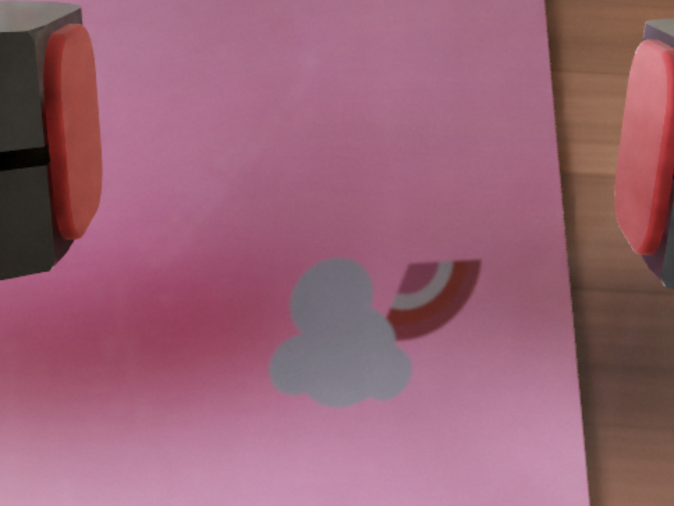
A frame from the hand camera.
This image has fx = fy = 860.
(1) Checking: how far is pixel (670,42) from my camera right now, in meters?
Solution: 0.139 m.
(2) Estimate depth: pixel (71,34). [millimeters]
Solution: 139 mm.
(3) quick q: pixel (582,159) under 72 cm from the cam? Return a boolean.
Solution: False
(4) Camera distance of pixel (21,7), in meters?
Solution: 0.155 m.
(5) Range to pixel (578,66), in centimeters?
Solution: 107.5 cm.
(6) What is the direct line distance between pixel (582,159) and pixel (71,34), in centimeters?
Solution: 93.6 cm.
